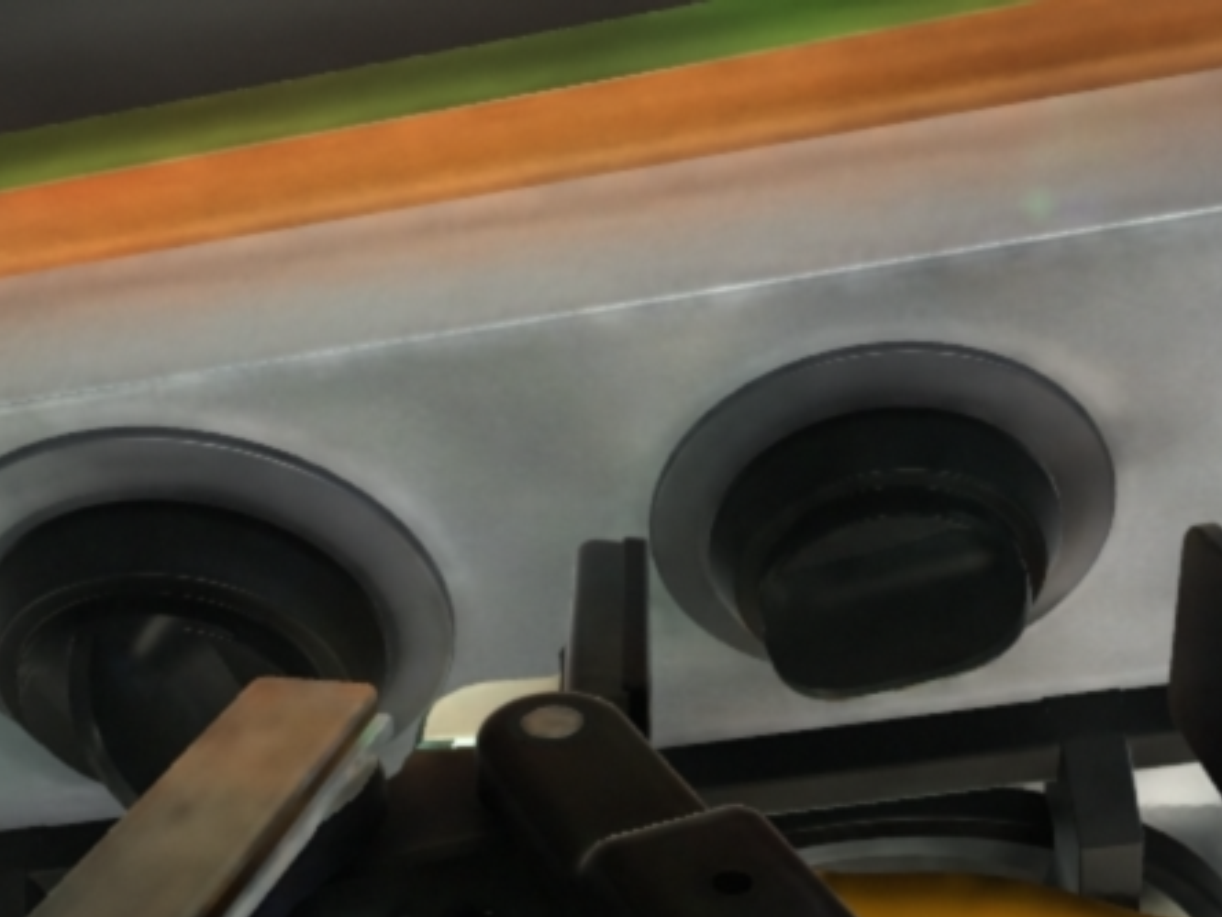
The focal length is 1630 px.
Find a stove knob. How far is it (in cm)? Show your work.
Position in the image: (857, 576)
Edges: (715, 591), (1062, 504)
Apparent size = √((1062 - 715)² + (591 - 504)²) = 358 px
Physical size ≈ 3.8 cm
Distance = focal length × physical size / apparent size = 1630 × 3.8 / 358 = 17.3 cm
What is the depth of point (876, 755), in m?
0.201
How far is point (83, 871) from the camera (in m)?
0.098
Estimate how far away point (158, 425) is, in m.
0.169
